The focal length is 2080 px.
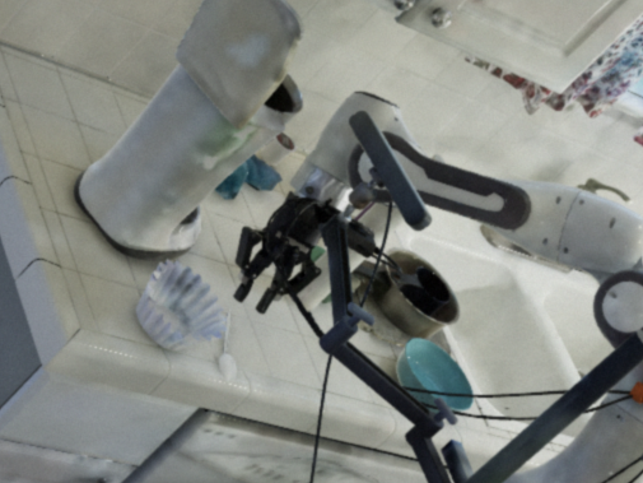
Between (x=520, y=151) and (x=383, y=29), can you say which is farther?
(x=520, y=151)

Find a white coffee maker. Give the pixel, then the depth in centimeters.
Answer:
[252, 82], 276.5 centimeters

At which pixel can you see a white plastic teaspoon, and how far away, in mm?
(228, 371), 2982 mm

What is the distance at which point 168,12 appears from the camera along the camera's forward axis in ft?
10.711

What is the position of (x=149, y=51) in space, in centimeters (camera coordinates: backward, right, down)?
(-331.8, -27.4, -30.3)

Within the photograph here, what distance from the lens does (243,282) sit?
300.8 centimetres

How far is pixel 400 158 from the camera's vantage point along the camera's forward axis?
9.378ft

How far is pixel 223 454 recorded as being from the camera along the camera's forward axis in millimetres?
3098

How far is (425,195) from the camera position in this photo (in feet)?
9.368

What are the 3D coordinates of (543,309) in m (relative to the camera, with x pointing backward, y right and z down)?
(-3.946, 0.420, 0.128)

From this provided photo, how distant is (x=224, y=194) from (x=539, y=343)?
2.761 ft

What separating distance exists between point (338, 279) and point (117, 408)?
1.611 feet

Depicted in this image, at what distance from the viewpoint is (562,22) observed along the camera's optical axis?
3.108 metres

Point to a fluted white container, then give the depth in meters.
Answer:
[180,316], 2.992 meters

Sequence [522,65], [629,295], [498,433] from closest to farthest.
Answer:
[629,295], [522,65], [498,433]

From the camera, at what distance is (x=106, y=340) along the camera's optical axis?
111.76 inches

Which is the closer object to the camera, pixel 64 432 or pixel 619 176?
pixel 64 432

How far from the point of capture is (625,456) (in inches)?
110.50

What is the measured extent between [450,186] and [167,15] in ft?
2.146

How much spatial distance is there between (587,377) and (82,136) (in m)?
1.036
